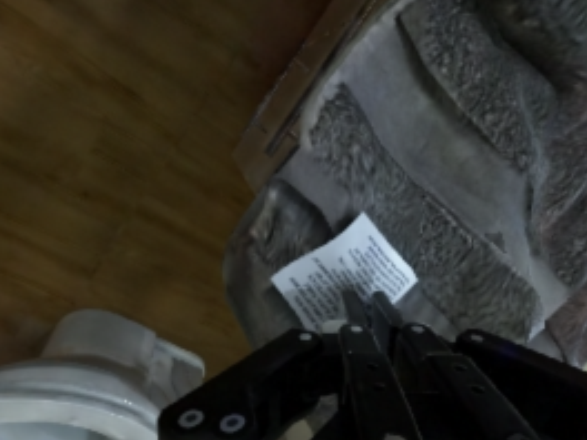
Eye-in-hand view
In camera coordinates, the brown panel at 283,74 has a depth of 681 mm.
In camera coordinates, the spot at 12,181 has a depth of 934 mm.
In camera coordinates, the spot at 459,101 has a depth of 188 mm.
In camera coordinates, the spot at 130,98 has a depth of 949 mm.
In camera coordinates, the spot at 87,305 has a depth of 1050 mm.
